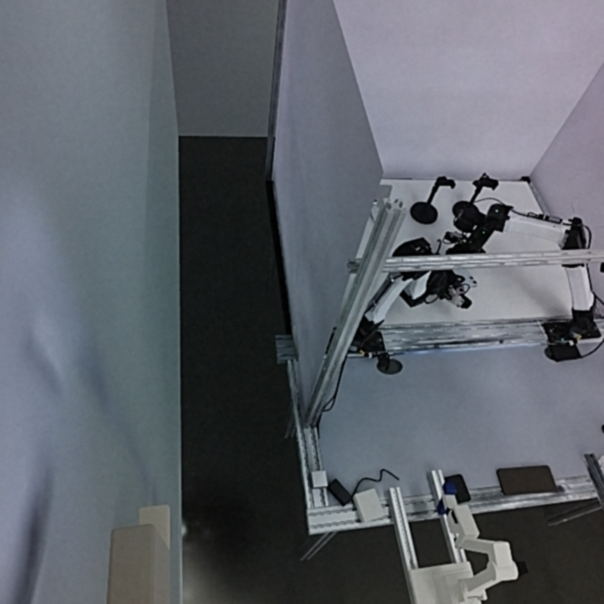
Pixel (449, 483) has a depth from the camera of 1.28 m.
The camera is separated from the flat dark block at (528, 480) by 1.46 m.
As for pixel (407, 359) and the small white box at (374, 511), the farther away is pixel (407, 359).
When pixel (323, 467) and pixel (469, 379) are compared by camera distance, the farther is pixel (469, 379).
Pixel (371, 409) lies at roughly 1.53 m from the camera.
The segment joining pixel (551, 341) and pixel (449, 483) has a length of 0.75 m.
